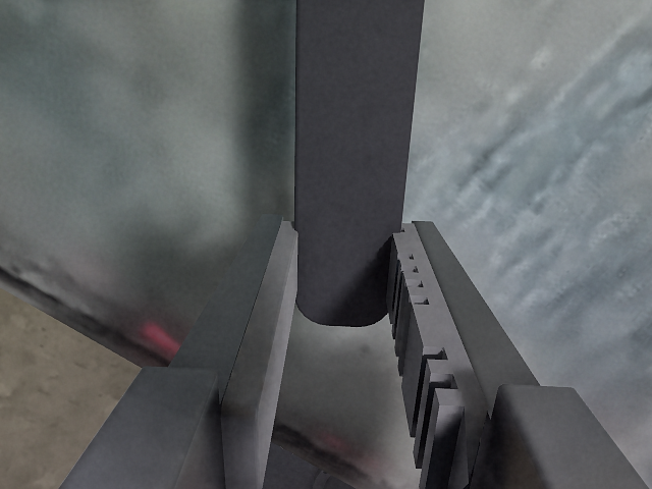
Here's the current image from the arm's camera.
the short dark grey strap at pixel column 350, row 109 or pixel column 4, row 30 in front: The short dark grey strap at pixel column 350, row 109
pixel column 299, row 137 depth: 67 mm
est. distance the short dark grey strap at pixel column 350, row 109 to pixel column 112, row 182: 102 mm
